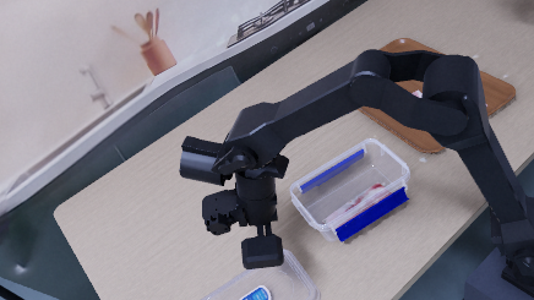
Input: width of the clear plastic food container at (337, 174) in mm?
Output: That'd be about 213mm.
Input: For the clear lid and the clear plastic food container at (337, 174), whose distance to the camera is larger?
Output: The clear plastic food container.
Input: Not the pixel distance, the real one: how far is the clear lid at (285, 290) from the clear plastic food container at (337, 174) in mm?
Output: Best guess: 262mm.
